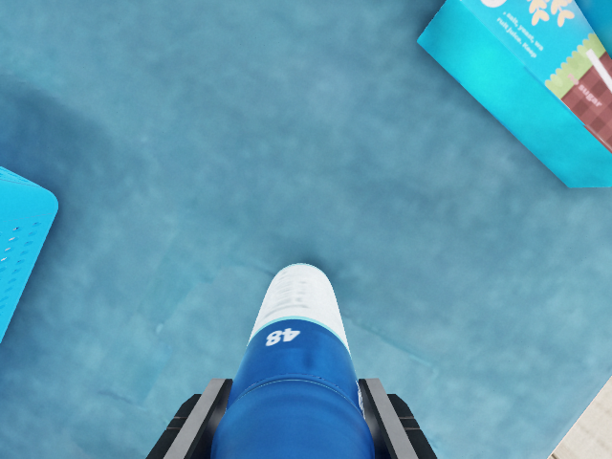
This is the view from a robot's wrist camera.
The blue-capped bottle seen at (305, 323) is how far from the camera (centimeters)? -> Approximately 11.5 centimeters.
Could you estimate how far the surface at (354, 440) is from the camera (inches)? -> Approximately 2.8 inches.
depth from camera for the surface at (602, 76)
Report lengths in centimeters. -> Approximately 15.9 centimeters.
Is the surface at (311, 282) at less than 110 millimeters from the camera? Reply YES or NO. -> NO.
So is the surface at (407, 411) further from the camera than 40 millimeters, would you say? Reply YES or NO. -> YES.
